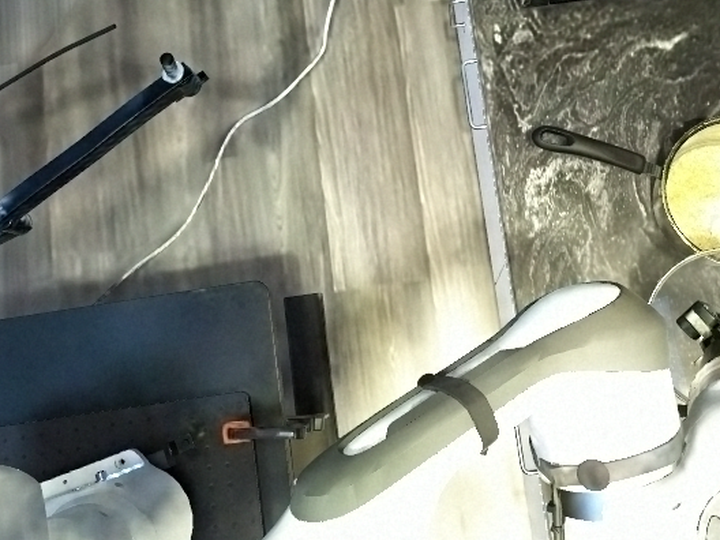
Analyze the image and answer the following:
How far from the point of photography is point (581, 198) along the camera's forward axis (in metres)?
0.946

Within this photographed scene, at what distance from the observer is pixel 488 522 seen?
1.772 m

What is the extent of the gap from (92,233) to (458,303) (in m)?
0.929

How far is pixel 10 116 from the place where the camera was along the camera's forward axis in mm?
2029

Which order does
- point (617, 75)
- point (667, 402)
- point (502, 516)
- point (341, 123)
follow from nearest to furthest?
1. point (667, 402)
2. point (617, 75)
3. point (502, 516)
4. point (341, 123)

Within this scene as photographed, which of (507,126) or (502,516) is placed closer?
(507,126)

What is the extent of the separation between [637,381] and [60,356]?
891 mm

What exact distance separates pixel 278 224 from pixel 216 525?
95.2 centimetres

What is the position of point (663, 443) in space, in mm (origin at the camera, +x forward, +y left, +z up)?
(460, -183, -104)

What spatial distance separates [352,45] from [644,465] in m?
1.622

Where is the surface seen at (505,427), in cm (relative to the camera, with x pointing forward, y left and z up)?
(43.0, -8.1, -8.7)

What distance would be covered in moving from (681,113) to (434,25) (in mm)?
1062

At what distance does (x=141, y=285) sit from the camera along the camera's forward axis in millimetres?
1939

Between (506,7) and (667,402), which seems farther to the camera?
(506,7)

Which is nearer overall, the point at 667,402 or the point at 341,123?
the point at 667,402

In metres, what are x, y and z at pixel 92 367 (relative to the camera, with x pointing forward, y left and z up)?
(1.116, 0.371, -0.133)

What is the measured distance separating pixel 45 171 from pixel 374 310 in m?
1.261

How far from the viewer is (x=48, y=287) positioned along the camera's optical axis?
1.973 meters

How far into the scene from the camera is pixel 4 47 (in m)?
2.049

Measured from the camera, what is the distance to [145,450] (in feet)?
3.556

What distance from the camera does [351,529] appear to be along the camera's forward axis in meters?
0.388

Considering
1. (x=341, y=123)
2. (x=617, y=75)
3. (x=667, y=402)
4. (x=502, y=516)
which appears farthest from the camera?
(x=341, y=123)

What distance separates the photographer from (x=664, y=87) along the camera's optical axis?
0.942 meters
